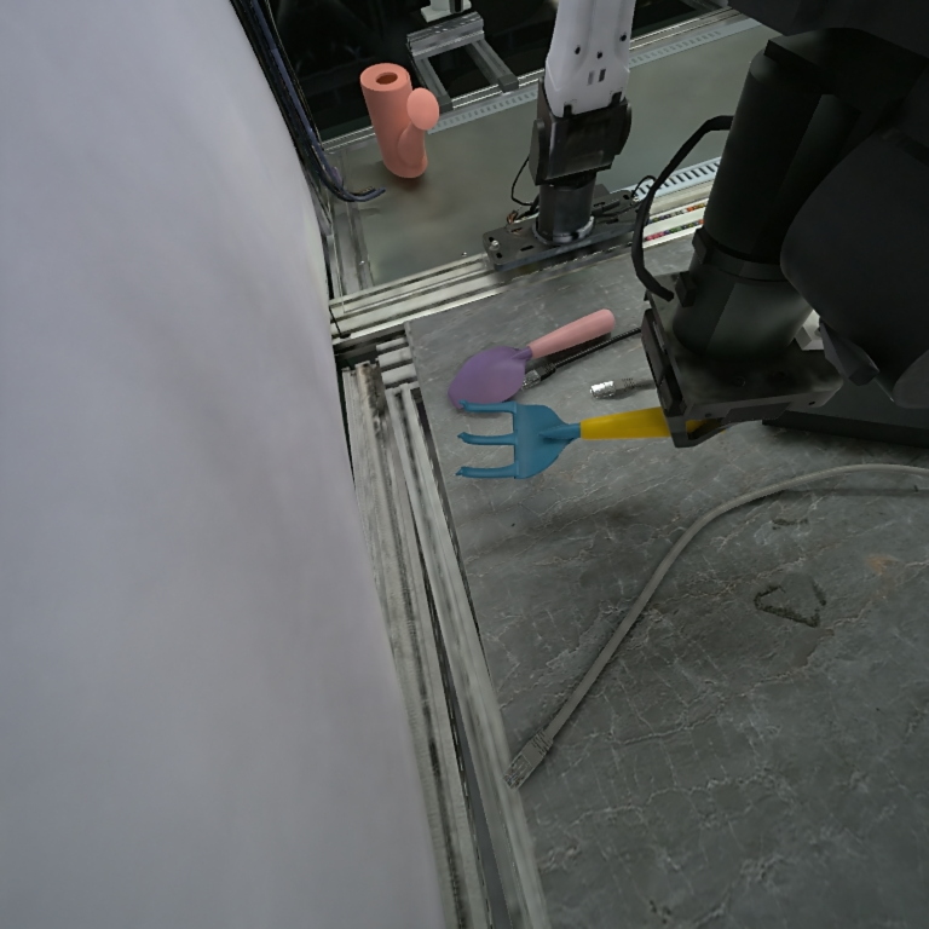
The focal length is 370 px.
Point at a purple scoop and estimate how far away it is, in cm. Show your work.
Position in the image: (486, 380)
Edge pixels: (448, 398), (613, 316)
Size in pixels = sqrt((613 - 448)^2 + (398 - 316)^2) = 184 px
True size: about 19.6 cm
Distance from the camera = focal length * true size / size in pixels = 370 * 19.6 / 184 = 39.4 cm
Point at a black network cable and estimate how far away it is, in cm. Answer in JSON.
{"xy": [544, 371], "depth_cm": 39.5}
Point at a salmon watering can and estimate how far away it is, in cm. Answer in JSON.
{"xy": [386, 102], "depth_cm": 53.3}
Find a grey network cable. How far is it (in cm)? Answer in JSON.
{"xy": [525, 767], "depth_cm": 25.0}
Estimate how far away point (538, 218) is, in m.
0.46
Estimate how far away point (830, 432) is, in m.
0.33
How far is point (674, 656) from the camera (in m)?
0.28
